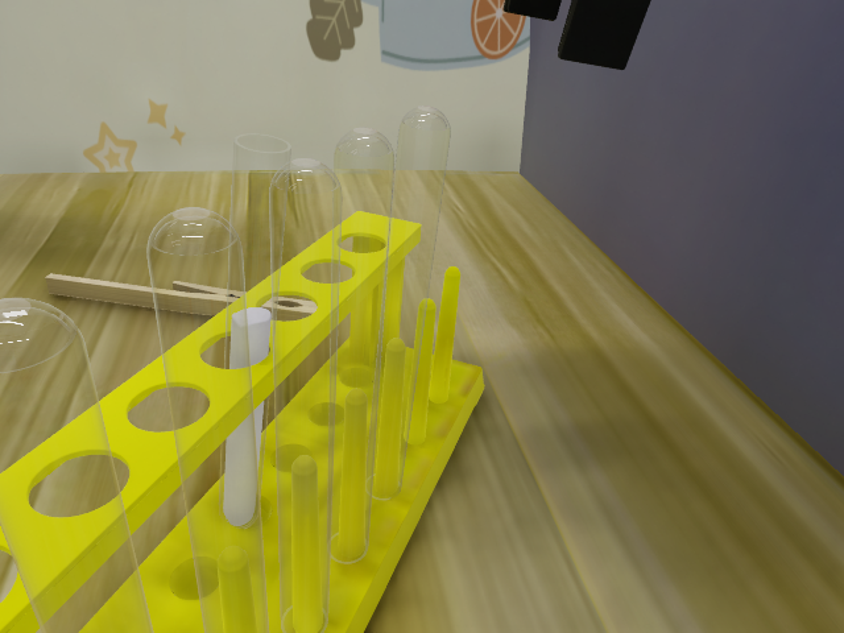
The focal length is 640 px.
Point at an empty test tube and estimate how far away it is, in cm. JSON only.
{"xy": [314, 255], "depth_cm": 13.3}
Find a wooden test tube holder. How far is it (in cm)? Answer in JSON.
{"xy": [66, 284], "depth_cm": 39.1}
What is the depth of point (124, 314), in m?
0.384
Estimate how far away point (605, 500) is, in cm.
28.2
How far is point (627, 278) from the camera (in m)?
0.480
